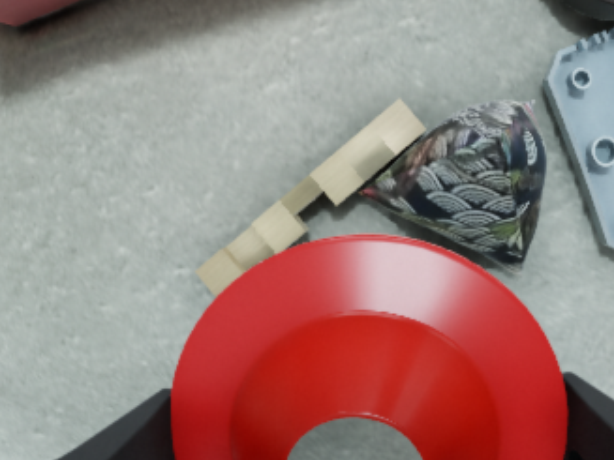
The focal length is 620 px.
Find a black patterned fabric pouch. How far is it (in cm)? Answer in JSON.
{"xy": [481, 183], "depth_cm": 15.0}
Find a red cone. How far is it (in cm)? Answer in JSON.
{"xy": [322, 329], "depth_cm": 9.6}
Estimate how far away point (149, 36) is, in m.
0.194
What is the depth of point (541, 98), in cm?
18.7
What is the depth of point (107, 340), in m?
0.191
